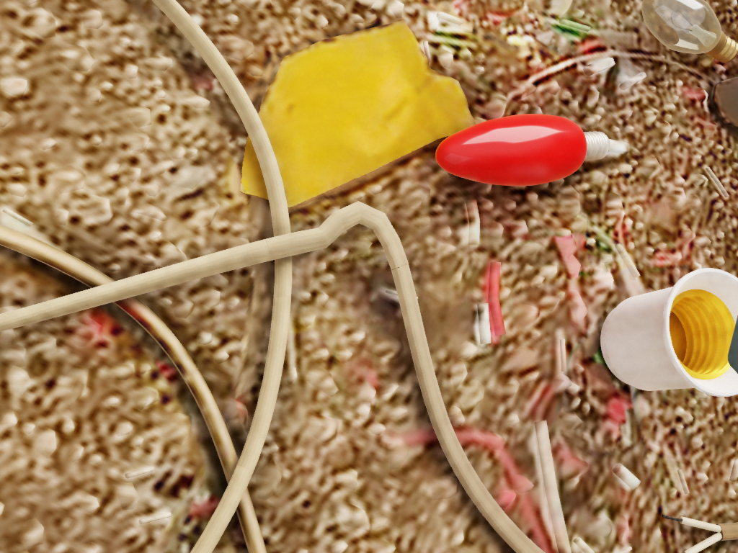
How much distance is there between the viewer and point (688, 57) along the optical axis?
0.320 meters

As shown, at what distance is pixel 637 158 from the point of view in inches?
11.90

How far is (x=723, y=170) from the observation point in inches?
12.44

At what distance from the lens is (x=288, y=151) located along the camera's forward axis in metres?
0.253

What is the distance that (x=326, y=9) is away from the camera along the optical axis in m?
0.269

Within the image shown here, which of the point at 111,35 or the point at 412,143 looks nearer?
the point at 111,35

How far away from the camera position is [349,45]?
0.866ft

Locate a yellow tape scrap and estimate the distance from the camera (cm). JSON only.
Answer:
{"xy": [353, 95], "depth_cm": 26.2}

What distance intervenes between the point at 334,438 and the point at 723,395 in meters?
0.118

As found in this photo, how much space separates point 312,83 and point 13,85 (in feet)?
0.292

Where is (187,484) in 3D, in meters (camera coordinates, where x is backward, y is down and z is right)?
(-0.226, 0.059, -0.051)

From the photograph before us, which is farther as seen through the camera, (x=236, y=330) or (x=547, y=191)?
(x=547, y=191)

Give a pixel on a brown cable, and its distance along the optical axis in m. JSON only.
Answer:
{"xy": [195, 387], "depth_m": 0.226}

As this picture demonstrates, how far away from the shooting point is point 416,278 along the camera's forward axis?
10.30 inches

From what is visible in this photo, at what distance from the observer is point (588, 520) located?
26.7 centimetres

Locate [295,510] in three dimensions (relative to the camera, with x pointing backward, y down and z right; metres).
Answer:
(-0.235, 0.069, -0.022)

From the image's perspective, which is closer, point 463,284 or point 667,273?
point 463,284

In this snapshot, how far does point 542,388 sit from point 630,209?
3.08 inches

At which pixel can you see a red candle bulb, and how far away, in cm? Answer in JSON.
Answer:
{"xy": [502, 144], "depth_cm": 25.4}
